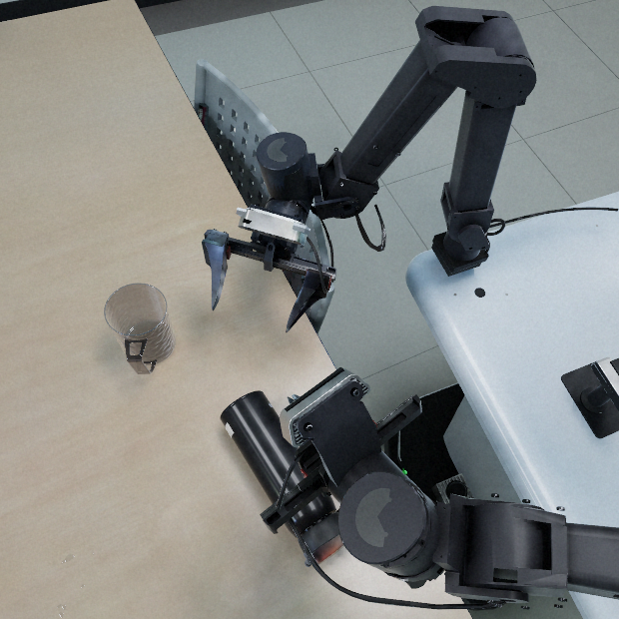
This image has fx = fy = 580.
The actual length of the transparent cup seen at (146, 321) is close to 11.8 centimeters.
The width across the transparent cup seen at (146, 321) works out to 7.7 centimeters.
